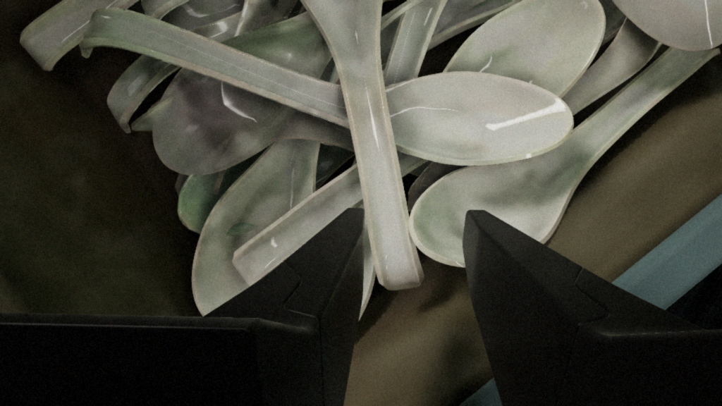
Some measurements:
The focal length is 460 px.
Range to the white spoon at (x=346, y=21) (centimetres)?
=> 16.7 cm
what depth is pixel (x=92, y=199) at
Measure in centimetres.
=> 15.7 cm
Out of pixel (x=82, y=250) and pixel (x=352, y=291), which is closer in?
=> Pixel (x=352, y=291)
